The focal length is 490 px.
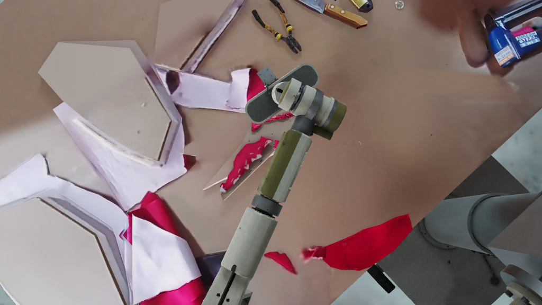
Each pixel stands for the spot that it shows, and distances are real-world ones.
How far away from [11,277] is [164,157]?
496 mm

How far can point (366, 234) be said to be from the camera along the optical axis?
47.16 inches

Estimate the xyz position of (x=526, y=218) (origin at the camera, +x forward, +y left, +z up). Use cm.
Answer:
(79.5, -41.4, -10.7)

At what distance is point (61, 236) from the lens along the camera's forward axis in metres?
1.252

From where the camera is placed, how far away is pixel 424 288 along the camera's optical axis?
1.764 meters

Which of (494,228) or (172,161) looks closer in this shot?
(494,228)

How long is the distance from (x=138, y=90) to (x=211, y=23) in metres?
0.258

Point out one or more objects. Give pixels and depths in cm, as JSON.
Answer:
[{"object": "red fabric strip", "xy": [345, 256], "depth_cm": 119.7}, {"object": "blue staple gun", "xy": [504, 27], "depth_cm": 119.2}, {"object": "beige polygonal cutout", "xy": [143, 123], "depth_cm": 126.6}]

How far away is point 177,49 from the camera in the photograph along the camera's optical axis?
1283 millimetres

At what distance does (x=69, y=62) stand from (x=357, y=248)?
89.4 centimetres

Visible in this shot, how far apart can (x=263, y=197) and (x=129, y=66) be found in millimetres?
720

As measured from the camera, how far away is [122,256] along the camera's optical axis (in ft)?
4.135

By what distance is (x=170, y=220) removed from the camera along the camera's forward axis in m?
1.248

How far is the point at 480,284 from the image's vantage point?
1743mm

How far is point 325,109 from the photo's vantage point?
75.8 centimetres

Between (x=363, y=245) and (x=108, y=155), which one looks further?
(x=108, y=155)

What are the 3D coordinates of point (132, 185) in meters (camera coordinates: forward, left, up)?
(1.281, 0.361, -0.086)

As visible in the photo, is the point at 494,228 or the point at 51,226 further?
the point at 51,226
